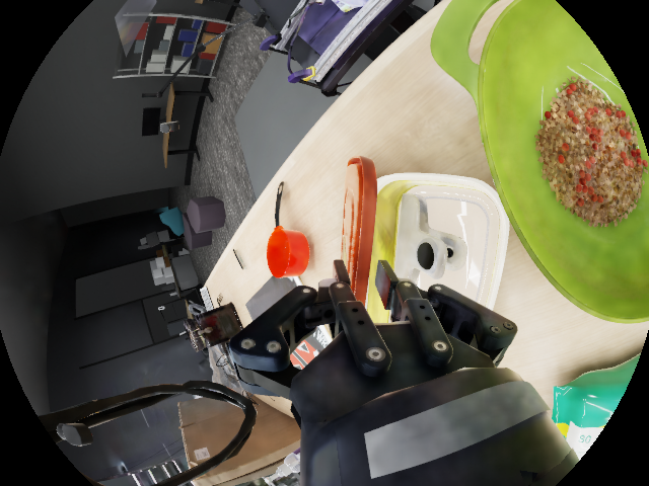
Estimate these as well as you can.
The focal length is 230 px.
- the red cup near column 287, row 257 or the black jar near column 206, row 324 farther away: the black jar
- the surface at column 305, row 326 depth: 0.12 meters
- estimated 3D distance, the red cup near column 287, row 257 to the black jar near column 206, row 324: 0.45 meters
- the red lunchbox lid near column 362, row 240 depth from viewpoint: 0.16 meters
